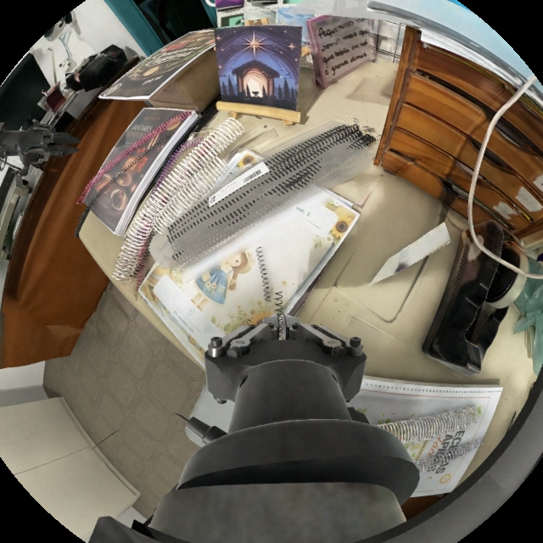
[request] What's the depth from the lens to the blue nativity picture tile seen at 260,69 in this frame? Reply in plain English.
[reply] 10.3 inches.
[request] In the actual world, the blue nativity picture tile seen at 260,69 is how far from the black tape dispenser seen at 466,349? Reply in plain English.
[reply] It's about 19.1 inches.
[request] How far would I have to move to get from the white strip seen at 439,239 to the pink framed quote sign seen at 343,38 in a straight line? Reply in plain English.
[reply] Roughly 16.8 inches in a straight line.
